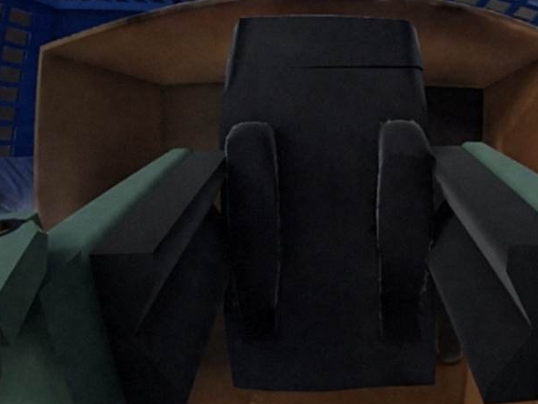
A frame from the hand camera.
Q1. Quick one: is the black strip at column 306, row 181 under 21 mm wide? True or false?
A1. False.

